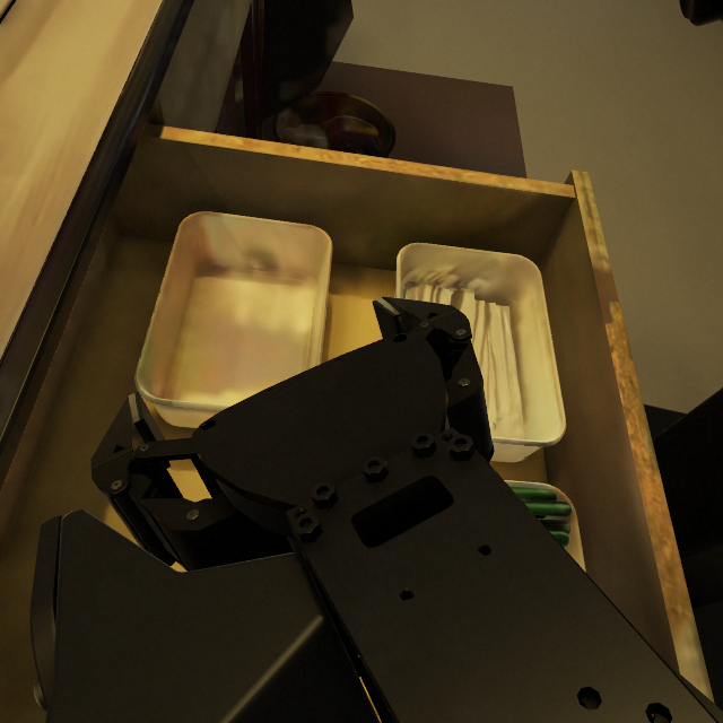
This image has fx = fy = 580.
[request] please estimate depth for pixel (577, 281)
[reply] 547 millimetres
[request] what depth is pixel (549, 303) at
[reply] 607 millimetres
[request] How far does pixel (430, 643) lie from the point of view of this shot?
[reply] 91 millimetres
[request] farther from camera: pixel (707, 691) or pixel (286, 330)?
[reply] Pixel (286, 330)
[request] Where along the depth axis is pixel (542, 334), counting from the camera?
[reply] 577 millimetres
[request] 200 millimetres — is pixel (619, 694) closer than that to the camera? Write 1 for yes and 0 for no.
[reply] 1
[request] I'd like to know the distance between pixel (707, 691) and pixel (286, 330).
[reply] 455 millimetres
